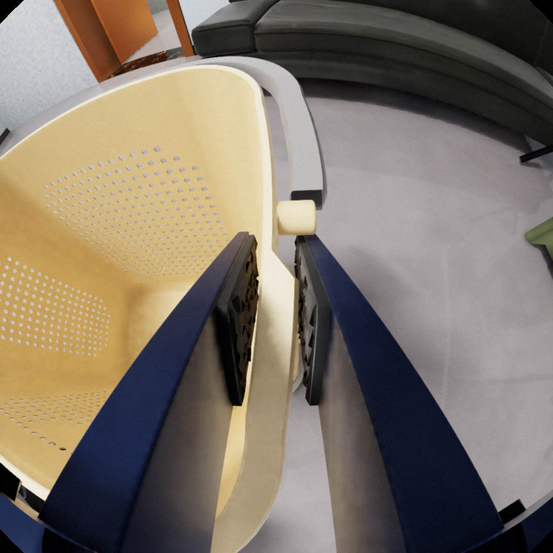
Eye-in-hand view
Give me the difference in range between the spot at pixel (419, 373) and the large cream basket near (228, 145), the first being farther. around 13.6 in
From the camera, how far is the spot at pixel (292, 186)? around 2.7 in
Could you figure out which of the spot at pixel (449, 164) and the spot at pixel (234, 34) is farther away? the spot at pixel (449, 164)
Which lies at the greater depth: the spot at pixel (494, 452) or the spot at pixel (457, 80)? the spot at pixel (457, 80)
Can you tell how far the spot at pixel (142, 167) is from the camera? around 7.0 in
How far from the large cream basket near (228, 145) is the spot at pixel (292, 186)? around 4.4 in
How far is the spot at pixel (494, 452) to the spot at pixel (419, 373)? around 14.3 in
